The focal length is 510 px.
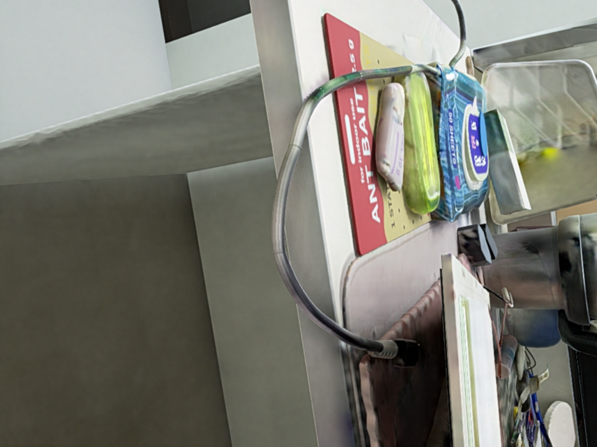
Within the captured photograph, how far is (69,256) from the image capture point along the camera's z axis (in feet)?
3.129

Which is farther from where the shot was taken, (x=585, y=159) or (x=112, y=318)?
(x=112, y=318)

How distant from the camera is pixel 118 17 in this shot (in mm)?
1122

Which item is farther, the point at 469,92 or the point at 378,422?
the point at 469,92

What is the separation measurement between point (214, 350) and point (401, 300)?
109.9 centimetres

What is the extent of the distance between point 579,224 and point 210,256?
946 millimetres

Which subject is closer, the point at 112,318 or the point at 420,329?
the point at 420,329

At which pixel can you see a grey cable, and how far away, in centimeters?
(397,348), 22.4 centimeters

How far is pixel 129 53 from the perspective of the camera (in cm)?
114.2

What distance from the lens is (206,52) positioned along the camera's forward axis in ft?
3.924

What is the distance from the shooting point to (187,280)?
1232 millimetres

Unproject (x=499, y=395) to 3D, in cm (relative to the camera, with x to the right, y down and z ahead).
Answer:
(18.9, 16.2, 48.0)

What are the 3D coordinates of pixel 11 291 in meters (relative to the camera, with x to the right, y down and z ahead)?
(-0.478, 0.114, 0.850)

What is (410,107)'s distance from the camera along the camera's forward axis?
28.0cm

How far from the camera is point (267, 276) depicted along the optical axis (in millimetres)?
1199

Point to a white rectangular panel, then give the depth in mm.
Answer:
(463, 296), 190 mm

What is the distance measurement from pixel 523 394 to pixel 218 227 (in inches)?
33.91

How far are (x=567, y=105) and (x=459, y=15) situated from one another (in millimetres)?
176

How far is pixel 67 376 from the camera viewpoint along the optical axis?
3.036 ft
